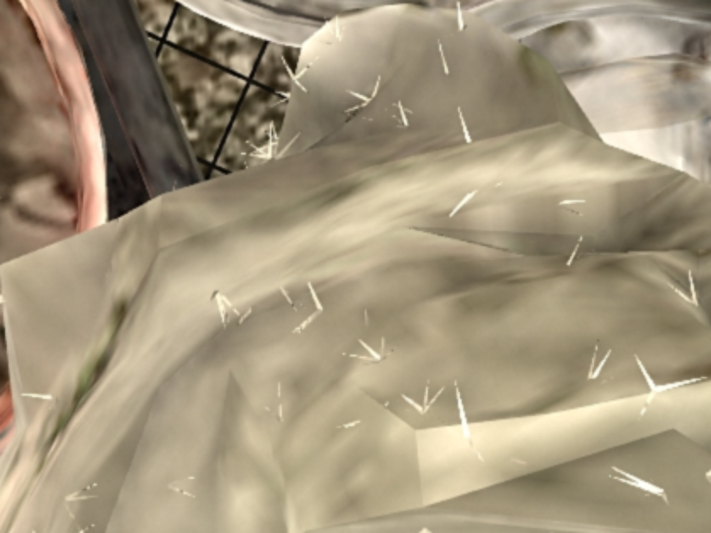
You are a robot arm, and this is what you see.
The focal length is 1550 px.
**Tell me the distance from the viewpoint to the spot at pixel (72,409). Answer in a sentence.**
I'd estimate 3.5 inches.

**What's the straight distance from the spot at pixel (156,342) over to the spot at pixel (319,272)? Tell me briefly.**
About 0.4 inches.

**Report the depth value at the spot at pixel (319,272). Tell me briefly.**
Close to 3.7 inches.

**Depth estimate for the spot at pixel (156,342), please. Tell me briefly.**
3.5 inches, roughly.

**Find the depth of the spot at pixel (538,355). Tell me briefly.**
Somewhere near 3.3 inches.

